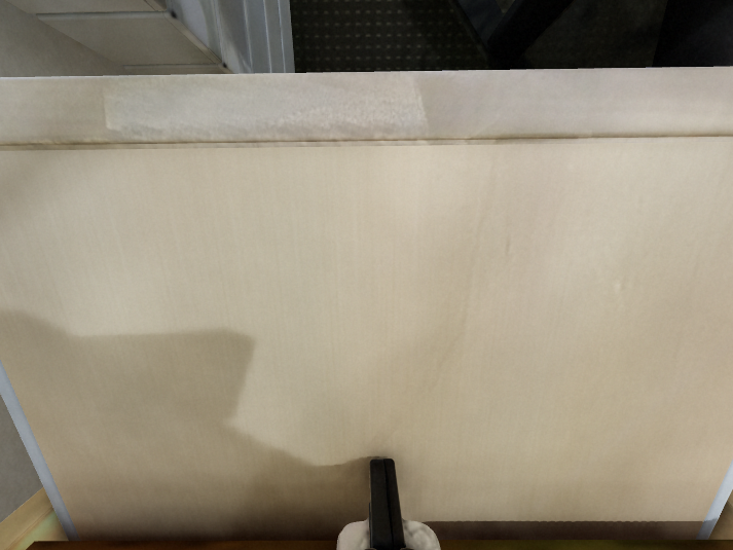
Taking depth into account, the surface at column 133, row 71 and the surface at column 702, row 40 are 129 centimetres apart.
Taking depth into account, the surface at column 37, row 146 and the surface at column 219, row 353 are 9 centimetres apart.
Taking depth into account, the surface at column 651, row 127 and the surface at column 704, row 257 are 6 centimetres apart.
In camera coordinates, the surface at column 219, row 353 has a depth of 10 centimetres.
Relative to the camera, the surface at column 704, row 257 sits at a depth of 9 centimetres.
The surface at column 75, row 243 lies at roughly 9 centimetres from the camera.
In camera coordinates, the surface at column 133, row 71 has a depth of 29 centimetres.
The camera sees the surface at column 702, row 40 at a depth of 63 centimetres.
